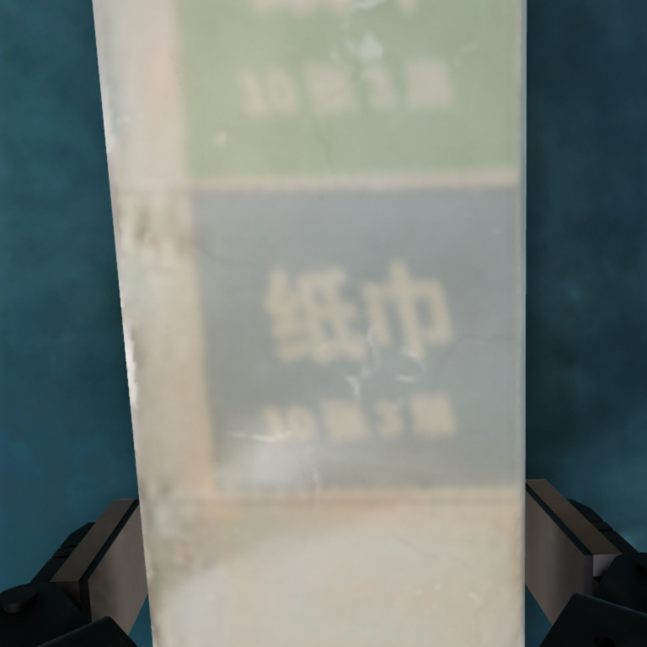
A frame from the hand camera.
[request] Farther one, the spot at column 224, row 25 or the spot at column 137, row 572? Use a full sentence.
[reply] Of the spot at column 224, row 25 and the spot at column 137, row 572, the camera is farther from the spot at column 137, row 572.
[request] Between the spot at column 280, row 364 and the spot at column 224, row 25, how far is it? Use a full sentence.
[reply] Going straight from the spot at column 224, row 25 to the spot at column 280, row 364 covers 0.060 m.
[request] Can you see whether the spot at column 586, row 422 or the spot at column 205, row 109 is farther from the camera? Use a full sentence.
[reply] Between the spot at column 205, row 109 and the spot at column 586, row 422, the one that lies farther from the camera is the spot at column 586, row 422.
